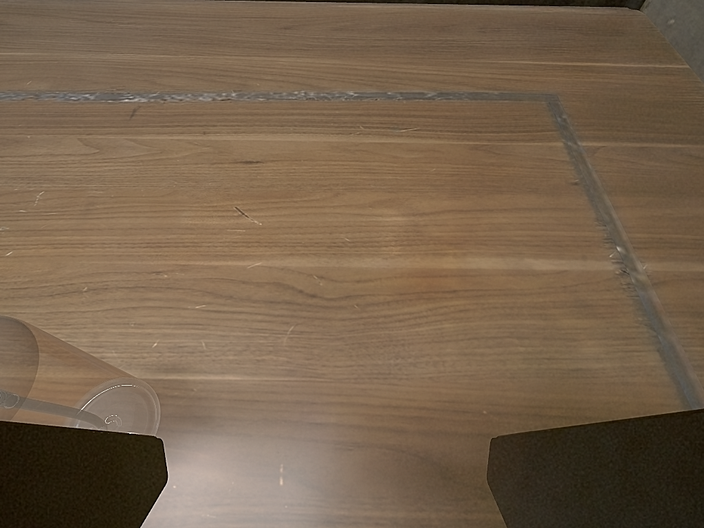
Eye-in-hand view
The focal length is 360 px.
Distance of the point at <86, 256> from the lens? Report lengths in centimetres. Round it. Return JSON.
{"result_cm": 35}

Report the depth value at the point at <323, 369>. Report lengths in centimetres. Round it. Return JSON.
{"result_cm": 29}

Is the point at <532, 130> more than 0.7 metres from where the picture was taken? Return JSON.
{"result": false}

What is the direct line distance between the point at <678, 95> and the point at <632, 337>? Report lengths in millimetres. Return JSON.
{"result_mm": 396}

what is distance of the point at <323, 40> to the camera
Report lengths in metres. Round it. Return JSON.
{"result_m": 0.55}

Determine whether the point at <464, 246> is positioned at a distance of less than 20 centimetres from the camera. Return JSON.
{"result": false}

